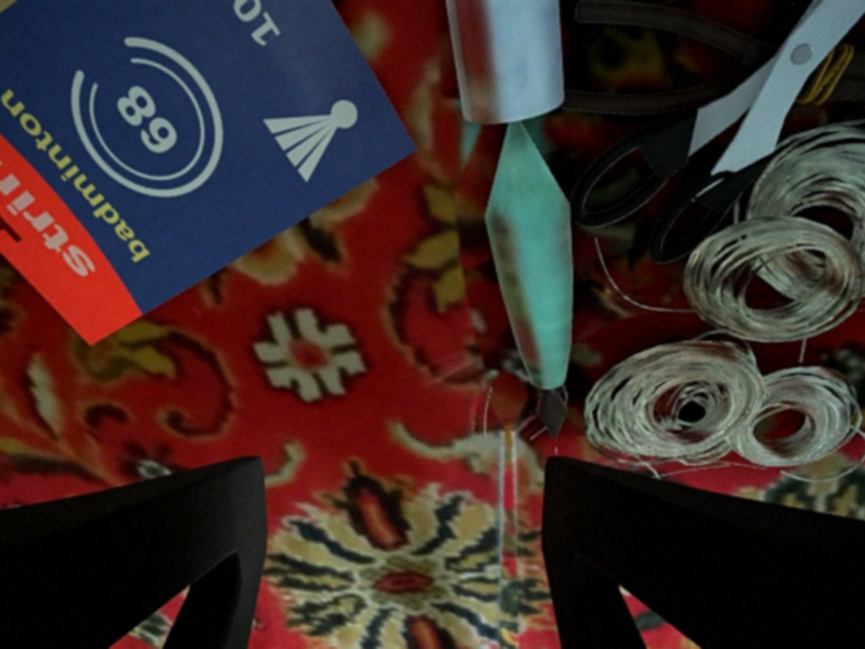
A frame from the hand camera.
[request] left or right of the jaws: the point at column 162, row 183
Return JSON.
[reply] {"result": "left"}
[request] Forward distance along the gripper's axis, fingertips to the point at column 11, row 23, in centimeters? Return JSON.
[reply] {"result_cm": 16.0}
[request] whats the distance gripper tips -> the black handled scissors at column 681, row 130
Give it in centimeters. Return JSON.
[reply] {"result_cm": 16.4}
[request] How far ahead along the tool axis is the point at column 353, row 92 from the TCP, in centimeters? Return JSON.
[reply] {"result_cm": 15.1}
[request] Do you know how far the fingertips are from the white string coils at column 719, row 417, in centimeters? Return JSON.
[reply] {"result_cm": 19.8}
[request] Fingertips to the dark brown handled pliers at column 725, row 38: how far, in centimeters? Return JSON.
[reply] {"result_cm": 17.7}
